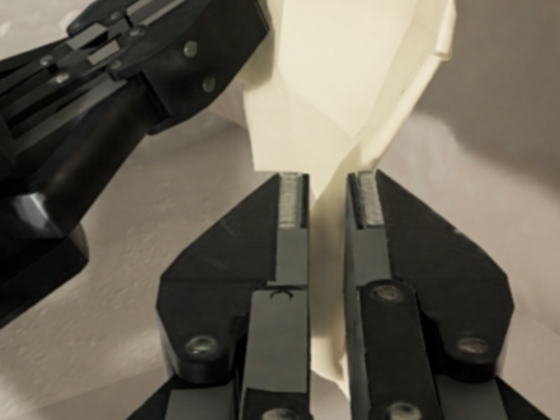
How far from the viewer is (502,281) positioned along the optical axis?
0.130 meters

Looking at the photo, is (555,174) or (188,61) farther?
(555,174)

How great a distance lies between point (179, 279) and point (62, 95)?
15.2 centimetres

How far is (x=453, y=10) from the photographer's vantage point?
0.178 metres

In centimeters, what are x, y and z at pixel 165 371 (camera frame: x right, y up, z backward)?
(-1.7, -2.4, -13.1)

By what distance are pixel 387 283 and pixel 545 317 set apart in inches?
10.24

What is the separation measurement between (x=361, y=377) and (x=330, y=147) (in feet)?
0.414

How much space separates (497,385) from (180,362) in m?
0.042

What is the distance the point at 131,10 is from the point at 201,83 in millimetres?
36

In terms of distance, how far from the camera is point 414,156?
1.388 ft

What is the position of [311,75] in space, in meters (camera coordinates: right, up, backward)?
(0.009, 0.037, -0.243)

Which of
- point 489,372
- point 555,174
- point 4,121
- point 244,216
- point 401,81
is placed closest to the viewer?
point 489,372

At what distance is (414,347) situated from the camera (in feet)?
0.383

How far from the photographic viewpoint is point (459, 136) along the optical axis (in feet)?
1.278

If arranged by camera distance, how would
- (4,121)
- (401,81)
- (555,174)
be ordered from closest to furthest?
(401,81), (4,121), (555,174)

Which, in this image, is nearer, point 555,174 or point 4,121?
point 4,121

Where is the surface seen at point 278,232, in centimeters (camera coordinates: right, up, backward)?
(0.0, -0.4, -14.4)

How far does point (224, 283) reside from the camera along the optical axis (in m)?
0.131

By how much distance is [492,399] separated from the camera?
0.115 m

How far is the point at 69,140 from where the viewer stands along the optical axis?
0.839 feet

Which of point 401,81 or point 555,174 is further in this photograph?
point 555,174

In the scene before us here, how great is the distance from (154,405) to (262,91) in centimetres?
21.0

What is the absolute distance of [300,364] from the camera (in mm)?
114
